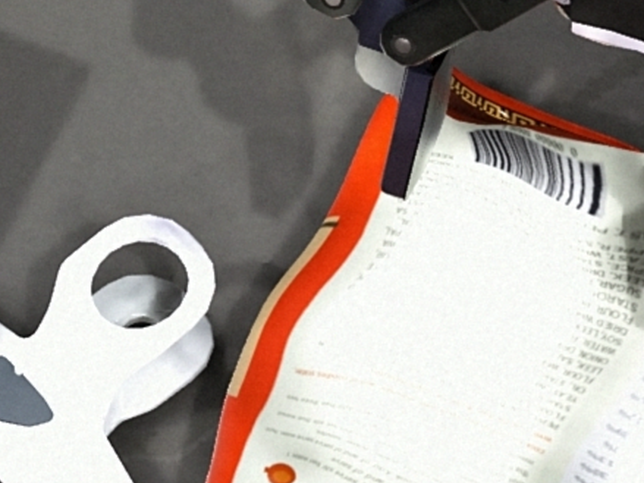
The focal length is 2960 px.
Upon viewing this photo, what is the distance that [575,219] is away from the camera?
2.529ft

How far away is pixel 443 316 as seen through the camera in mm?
758

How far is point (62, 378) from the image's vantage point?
77.3 cm

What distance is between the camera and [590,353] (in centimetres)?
75.6

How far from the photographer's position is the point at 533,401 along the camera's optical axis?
75.0cm

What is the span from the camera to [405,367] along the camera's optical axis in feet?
2.470

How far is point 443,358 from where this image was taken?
0.754 m

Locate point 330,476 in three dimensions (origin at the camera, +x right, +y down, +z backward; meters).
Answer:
(0.002, 0.058, -0.738)

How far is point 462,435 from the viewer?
0.745 meters

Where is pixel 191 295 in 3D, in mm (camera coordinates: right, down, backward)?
(-33, 14, -757)

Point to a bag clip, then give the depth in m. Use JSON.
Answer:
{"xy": [25, 438], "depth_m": 0.770}
